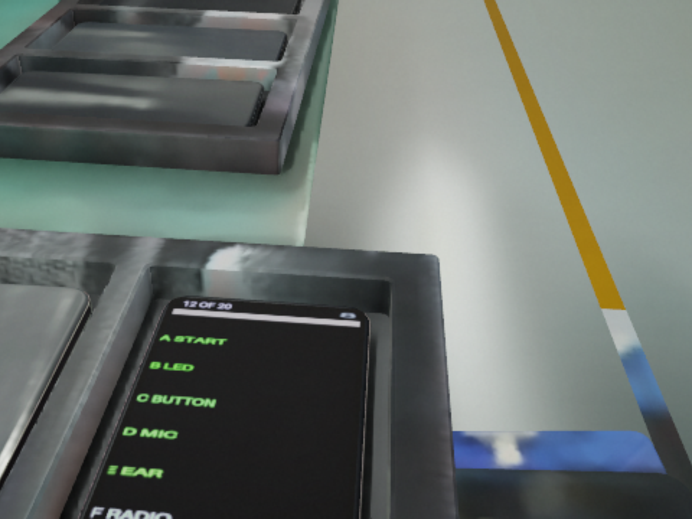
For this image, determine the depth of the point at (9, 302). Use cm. About 27.4cm
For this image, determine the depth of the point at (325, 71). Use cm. About 56.0cm
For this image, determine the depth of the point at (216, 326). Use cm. About 26.8cm
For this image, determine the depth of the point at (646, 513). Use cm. About 52.2cm
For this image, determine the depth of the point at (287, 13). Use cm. About 62.2cm
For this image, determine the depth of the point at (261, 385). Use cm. About 24.5cm
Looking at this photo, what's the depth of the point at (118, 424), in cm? About 22.9cm
